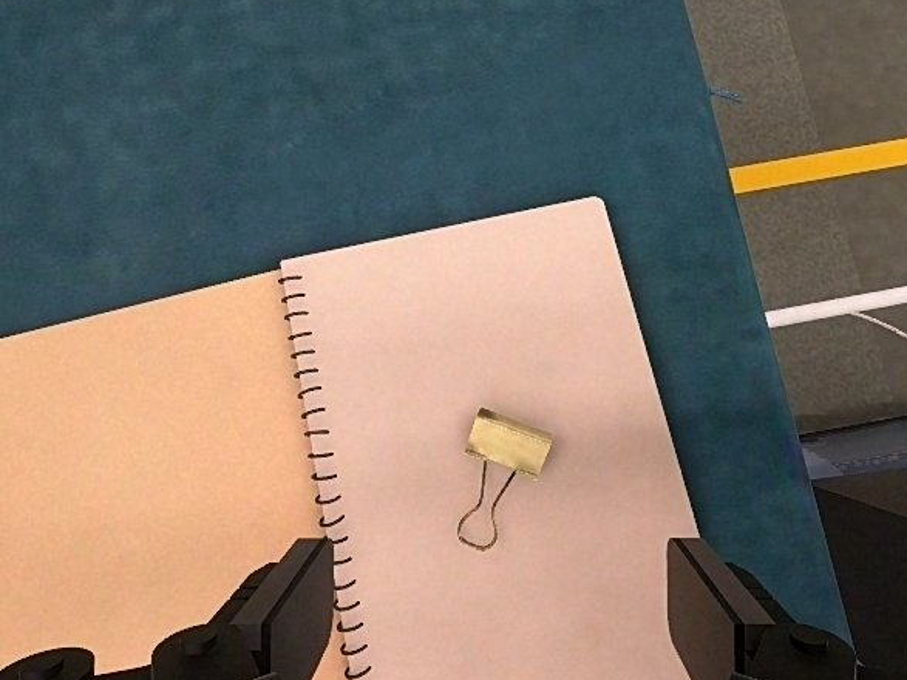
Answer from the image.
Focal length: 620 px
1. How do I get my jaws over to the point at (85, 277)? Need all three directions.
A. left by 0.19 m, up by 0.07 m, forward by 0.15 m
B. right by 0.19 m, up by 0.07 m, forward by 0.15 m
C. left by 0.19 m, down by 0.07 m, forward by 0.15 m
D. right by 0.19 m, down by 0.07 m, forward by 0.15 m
A
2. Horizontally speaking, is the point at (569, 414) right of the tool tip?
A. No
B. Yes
B
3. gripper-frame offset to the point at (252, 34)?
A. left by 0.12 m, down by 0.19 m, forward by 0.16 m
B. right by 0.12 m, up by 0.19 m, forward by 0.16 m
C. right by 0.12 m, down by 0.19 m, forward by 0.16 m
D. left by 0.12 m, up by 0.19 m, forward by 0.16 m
D
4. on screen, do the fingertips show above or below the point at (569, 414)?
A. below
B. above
A
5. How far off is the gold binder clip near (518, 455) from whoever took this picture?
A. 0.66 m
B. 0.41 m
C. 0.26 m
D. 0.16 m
C
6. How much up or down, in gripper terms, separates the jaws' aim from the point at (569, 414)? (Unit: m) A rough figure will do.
up by 0.01 m
